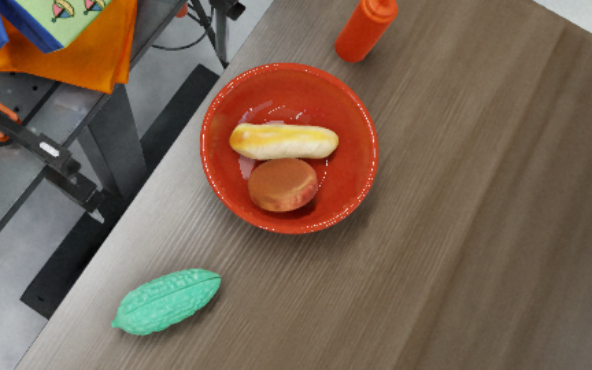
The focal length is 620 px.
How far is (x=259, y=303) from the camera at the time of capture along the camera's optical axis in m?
0.560

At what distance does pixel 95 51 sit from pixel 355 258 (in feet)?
1.007

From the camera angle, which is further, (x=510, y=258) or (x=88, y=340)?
(x=510, y=258)

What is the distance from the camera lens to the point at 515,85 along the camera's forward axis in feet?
2.170

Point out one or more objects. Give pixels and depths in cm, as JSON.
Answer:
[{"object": "green toy bitter gourd", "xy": [140, 311], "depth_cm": 50.3}, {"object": "bar clamp", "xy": [62, 165], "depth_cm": 49.5}, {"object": "toy burger patty", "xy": [276, 187], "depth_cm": 54.5}, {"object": "red bottle", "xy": [374, 6], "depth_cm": 55.2}]

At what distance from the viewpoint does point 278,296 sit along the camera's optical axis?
1.853 ft

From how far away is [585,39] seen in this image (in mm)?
691

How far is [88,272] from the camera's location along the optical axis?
54.3cm

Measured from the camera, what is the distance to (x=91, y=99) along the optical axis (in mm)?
559

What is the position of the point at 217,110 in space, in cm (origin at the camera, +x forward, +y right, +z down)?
(54.8, -7.1, -6.7)

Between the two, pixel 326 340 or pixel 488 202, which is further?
pixel 488 202

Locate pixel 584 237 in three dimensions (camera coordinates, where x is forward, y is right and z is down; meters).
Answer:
(0.628, 0.281, 0.051)

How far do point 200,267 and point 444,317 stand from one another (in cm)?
22.8

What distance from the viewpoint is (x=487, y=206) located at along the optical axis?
0.620 meters

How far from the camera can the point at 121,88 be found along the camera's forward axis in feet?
2.687

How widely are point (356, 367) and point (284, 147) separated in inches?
8.15

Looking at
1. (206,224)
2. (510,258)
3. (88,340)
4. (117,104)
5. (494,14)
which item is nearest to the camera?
(88,340)

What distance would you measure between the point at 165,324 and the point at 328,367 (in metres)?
0.150
